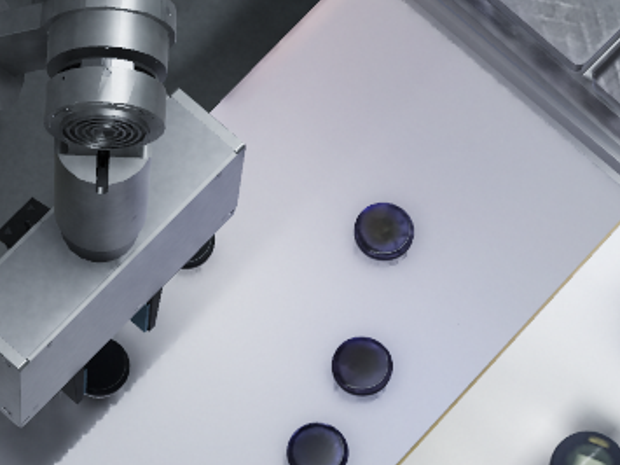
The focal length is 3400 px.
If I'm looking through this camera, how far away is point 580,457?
1.4 m
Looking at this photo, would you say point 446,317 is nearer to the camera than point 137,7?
no
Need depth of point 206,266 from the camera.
1.8 m
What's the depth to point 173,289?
1.8 m
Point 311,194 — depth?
1.8 m
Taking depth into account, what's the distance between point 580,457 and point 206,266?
0.5 m
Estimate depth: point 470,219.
1.8 m
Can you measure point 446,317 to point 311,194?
0.1 m
